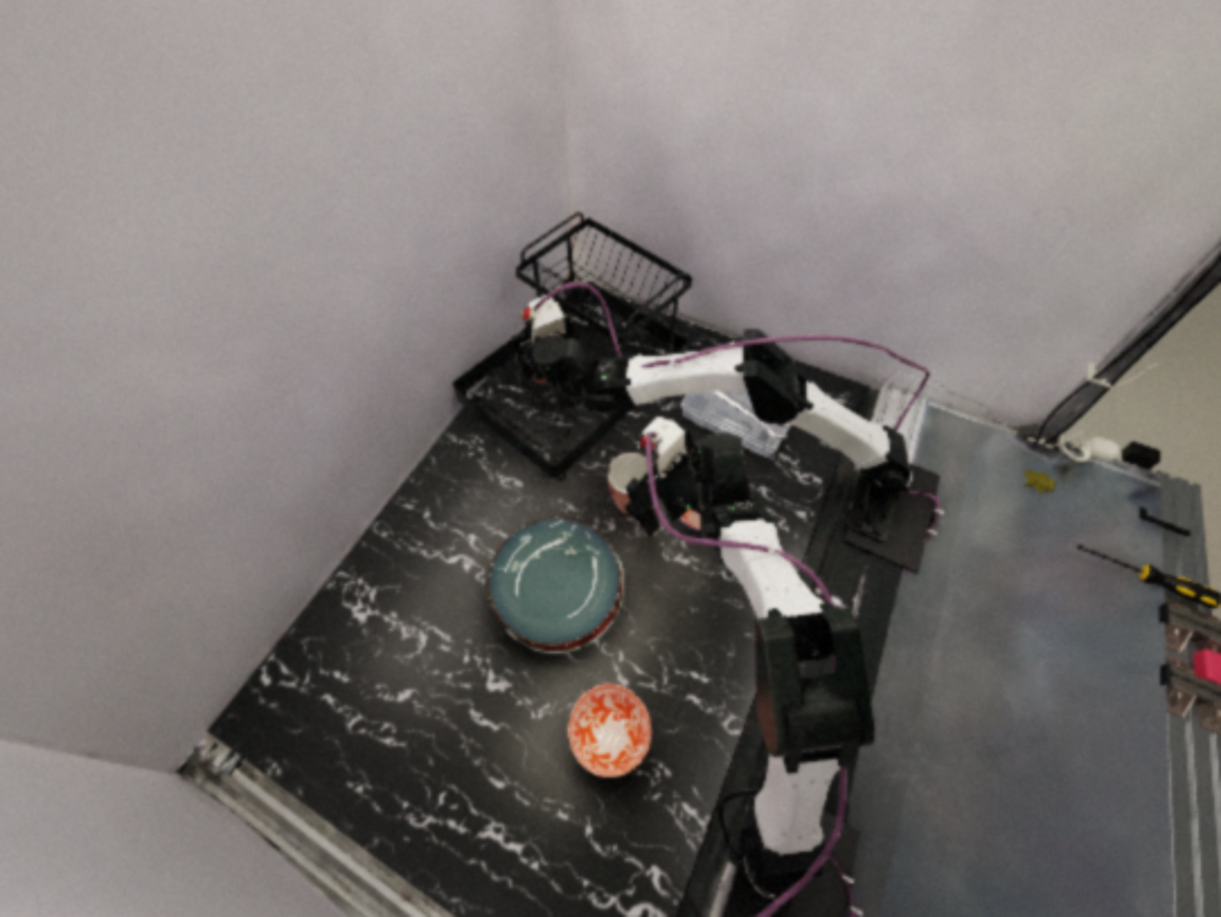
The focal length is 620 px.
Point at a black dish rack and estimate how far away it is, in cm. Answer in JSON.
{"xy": [663, 332], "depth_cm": 131.4}
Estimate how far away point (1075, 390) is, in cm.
107.3
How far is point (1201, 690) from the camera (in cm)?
90.6
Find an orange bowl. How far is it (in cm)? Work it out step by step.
Pixel: (598, 746)
Edge pixels: (567, 731), (651, 731)
Size in the image = 651 - 567 = 84 px
True size ~ 11.6 cm
Depth = focal length * true size / size in the image = 620 * 11.6 / 84 = 85.6 cm
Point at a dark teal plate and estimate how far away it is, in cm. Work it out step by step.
Pixel: (537, 571)
Edge pixels: (493, 612), (614, 551)
Size in the image = sqrt((614 - 493)**2 + (612 - 551)**2) = 136 px
True size ~ 21.3 cm
Depth = focal length * true size / size in the image = 620 * 21.3 / 136 = 97.1 cm
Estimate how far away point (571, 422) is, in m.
1.236
